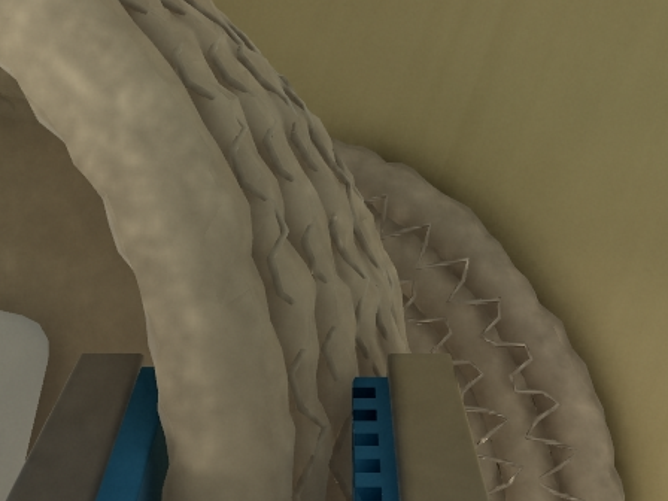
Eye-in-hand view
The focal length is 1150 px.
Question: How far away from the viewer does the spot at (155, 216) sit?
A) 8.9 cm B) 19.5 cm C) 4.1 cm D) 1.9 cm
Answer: A)

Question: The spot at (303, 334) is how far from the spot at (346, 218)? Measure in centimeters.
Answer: 1.9 cm

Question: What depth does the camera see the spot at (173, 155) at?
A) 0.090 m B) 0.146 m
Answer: A)

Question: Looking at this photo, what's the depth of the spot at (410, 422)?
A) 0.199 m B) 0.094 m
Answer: B)

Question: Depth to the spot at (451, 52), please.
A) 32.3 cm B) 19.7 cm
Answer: B)

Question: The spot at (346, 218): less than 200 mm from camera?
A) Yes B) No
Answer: A)

